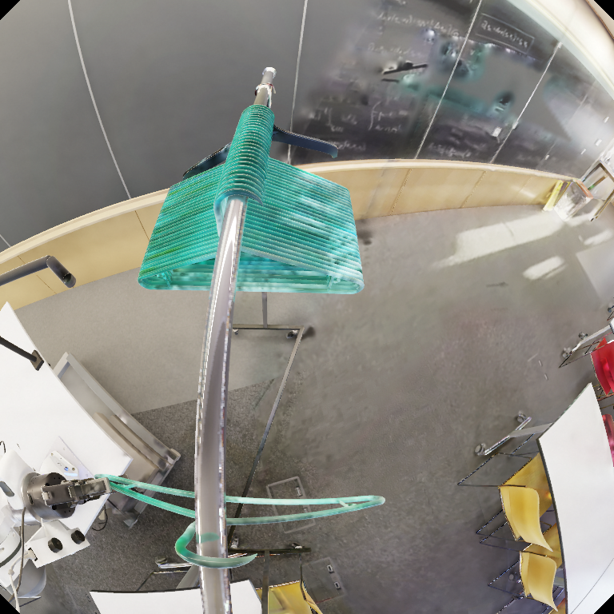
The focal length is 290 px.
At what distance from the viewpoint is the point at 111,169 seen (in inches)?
49.42

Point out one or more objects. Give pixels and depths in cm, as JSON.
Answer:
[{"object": "silver clothes rail", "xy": [229, 259], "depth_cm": 27.2}, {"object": "green hanger", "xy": [234, 521], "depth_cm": 22.9}]

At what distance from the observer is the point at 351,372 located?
73.94 inches

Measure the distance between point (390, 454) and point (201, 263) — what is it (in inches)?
67.03

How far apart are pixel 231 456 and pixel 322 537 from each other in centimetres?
76.3

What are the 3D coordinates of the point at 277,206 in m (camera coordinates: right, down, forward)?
(-0.051, -0.172, 0.475)

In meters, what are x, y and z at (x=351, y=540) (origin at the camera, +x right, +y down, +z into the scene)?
(0.275, 1.443, 1.373)

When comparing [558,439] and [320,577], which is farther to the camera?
[320,577]

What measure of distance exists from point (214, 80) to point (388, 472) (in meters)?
2.44

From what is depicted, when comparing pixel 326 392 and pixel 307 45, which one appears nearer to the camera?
pixel 307 45

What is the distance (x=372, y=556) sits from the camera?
132.0 cm

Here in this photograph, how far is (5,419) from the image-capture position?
75.7 centimetres

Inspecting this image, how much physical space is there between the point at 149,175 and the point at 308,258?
4.938 feet

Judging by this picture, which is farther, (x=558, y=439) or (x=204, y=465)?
(x=558, y=439)

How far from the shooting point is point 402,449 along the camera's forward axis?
1671 mm

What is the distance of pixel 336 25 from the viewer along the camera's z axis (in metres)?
0.95

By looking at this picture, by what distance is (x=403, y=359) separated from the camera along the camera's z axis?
6.434ft

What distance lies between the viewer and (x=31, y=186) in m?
1.03
